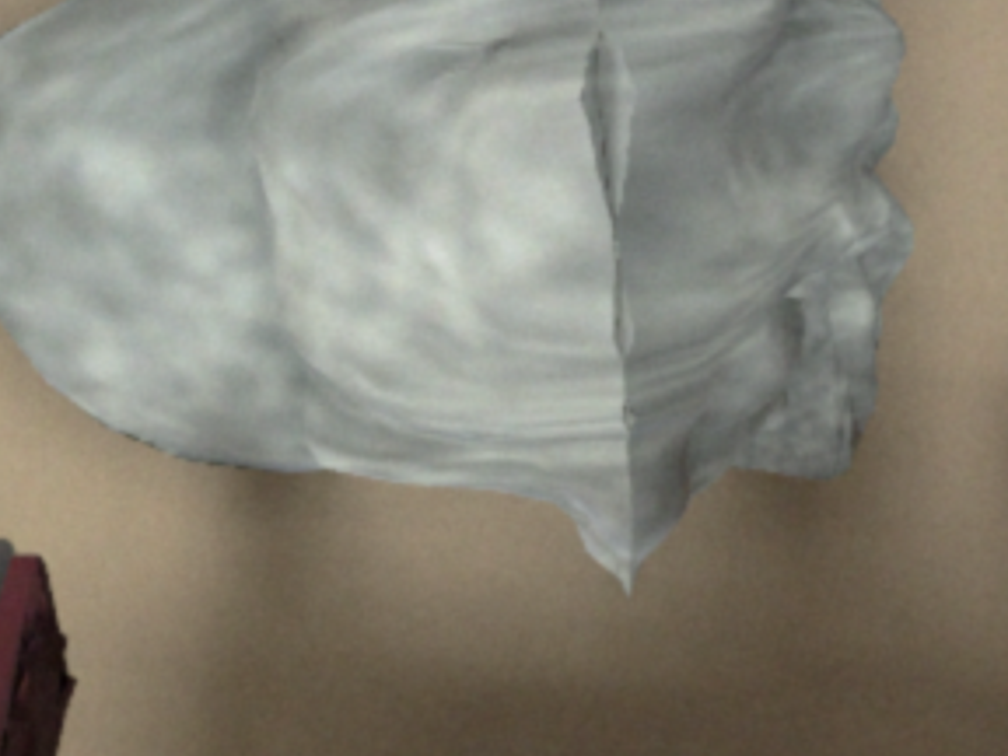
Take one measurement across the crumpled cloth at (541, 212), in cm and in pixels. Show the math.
True span ≈ 9.7 cm
Edge pixels: (80, 407), (902, 61)
Apparent span = √((902 - 80)² + (407 - 61)²) = 892 px
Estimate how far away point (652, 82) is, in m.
0.136
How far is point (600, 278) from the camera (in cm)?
14.1
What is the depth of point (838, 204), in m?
0.160
